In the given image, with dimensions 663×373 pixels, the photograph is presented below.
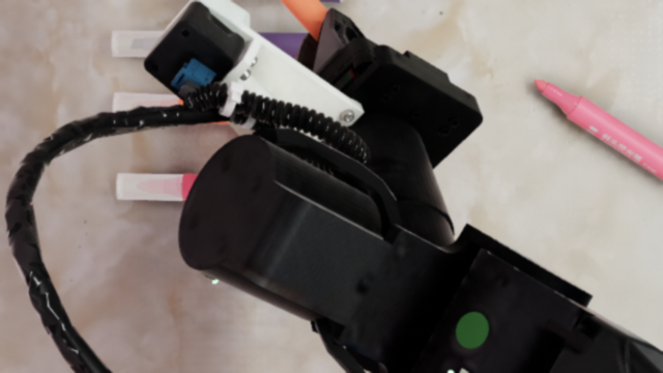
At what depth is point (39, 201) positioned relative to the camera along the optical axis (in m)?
0.835

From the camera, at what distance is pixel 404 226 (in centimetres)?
61.3

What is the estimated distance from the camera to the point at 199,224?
22.72 inches

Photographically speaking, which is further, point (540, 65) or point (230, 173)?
point (540, 65)

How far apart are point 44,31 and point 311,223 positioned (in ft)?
1.133

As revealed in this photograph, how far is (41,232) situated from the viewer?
83.5cm

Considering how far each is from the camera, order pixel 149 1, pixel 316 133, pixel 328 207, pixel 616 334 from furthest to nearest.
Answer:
pixel 149 1
pixel 316 133
pixel 328 207
pixel 616 334

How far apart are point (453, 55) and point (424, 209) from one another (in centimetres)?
22.6

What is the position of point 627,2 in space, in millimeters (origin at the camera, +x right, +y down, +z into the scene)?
(168, -104, 832)

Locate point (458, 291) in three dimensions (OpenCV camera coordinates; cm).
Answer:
(4.9, 4.0, 56.3)

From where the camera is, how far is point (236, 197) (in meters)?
0.565

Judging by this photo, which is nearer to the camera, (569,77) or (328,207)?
(328,207)

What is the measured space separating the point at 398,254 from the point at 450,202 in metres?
0.275

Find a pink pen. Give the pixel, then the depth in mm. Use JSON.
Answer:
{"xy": [635, 151], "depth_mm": 819}

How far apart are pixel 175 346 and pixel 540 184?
8.97 inches

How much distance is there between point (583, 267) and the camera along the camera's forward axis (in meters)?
0.836

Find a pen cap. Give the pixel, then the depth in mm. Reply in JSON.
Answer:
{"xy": [166, 181], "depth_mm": 820}

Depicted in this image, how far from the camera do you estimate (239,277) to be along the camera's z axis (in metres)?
0.562

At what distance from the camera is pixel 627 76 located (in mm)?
833
